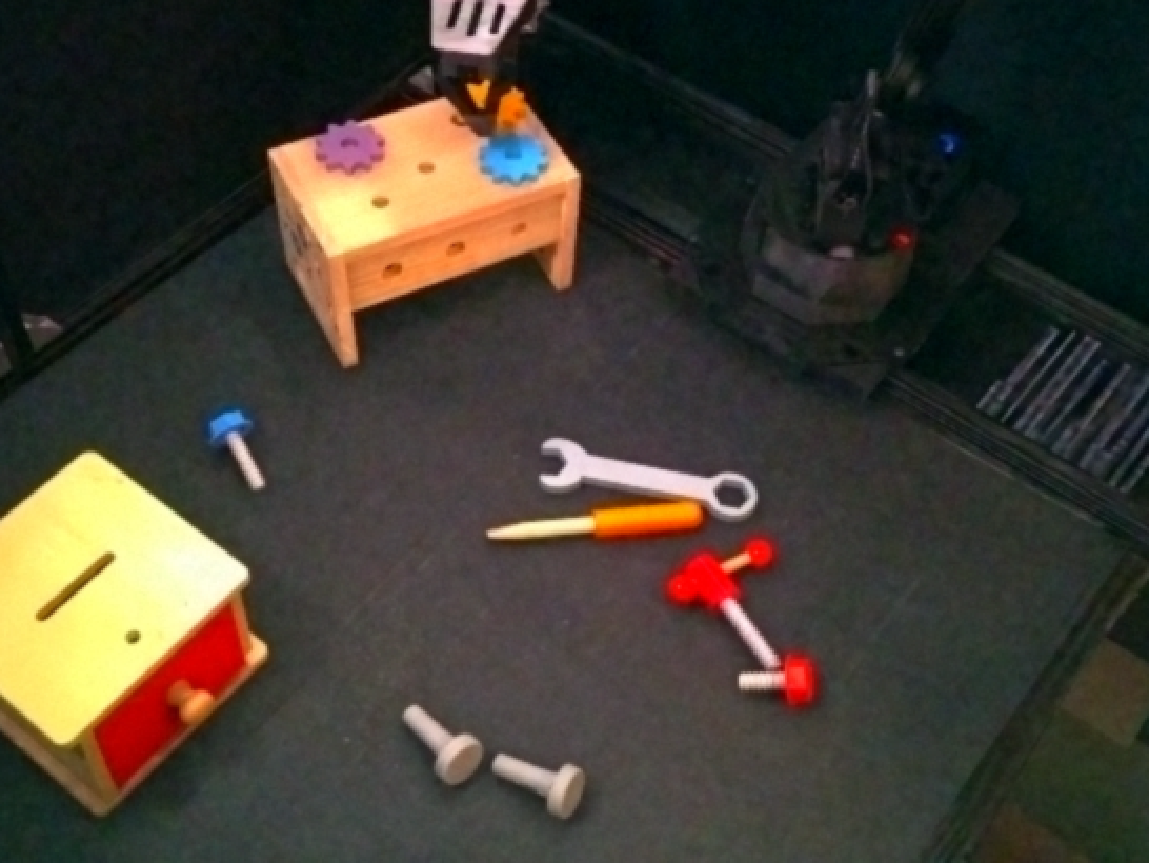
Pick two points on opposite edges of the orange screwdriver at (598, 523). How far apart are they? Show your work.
Actual size: about 15.6 cm
Opposite edges: (486, 533), (702, 514)
Size in pixels = sqrt((702 - 486)^2 + (533 - 514)^2) = 217 px
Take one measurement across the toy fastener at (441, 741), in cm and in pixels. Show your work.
Actual size: about 5.9 cm
Opposite edges: (408, 708), (472, 772)
Size in pixels = sqrt((472 - 408)^2 + (772 - 708)^2) = 91 px
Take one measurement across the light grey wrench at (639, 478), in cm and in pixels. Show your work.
Actual size: about 14.2 cm
Opposite edges: (566, 467), (757, 498)
Size in pixels = sqrt((757 - 566)^2 + (498 - 467)^2) = 193 px
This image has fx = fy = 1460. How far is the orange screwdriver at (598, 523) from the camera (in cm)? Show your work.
Distance = focal length * actual size / size in pixels = 1460 * 15.6 / 217 = 105.0 cm
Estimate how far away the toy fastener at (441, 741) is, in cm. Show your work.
Distance = focal length * actual size / size in pixels = 1460 * 5.9 / 91 = 94.7 cm
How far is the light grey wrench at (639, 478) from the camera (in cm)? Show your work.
Distance = focal length * actual size / size in pixels = 1460 * 14.2 / 193 = 107.4 cm
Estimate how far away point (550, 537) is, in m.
1.050
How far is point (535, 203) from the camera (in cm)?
111.5
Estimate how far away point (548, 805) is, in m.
0.899
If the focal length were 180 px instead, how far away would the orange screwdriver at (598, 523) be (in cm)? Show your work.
Distance = focal length * actual size / size in pixels = 180 * 15.6 / 217 = 12.9 cm
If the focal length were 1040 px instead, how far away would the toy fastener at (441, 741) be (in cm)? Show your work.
Distance = focal length * actual size / size in pixels = 1040 * 5.9 / 91 = 67.4 cm
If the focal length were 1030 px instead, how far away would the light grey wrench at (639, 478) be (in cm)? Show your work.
Distance = focal length * actual size / size in pixels = 1030 * 14.2 / 193 = 75.8 cm
